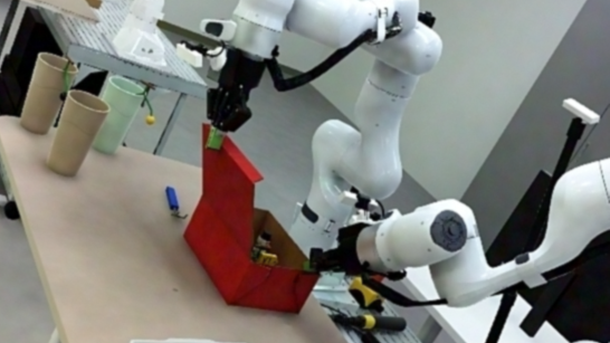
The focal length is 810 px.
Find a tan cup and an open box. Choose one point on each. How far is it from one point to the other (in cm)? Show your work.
Tan cup: pixel (66, 160), depth: about 161.4 cm
Open box: pixel (240, 276), depth: about 145.8 cm
Offset across the image: about 41.2 cm
Depth offset = 161.4 - 145.8 = 15.6 cm
Straight-line distance = sqrt(offset across the image^2 + depth offset^2) = sqrt(41.2^2 + 15.6^2) = 44.1 cm
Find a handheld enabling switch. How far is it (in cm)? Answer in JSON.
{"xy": [368, 323], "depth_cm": 200.1}
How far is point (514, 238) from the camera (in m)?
2.58
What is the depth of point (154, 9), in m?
3.09
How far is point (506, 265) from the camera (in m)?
1.35
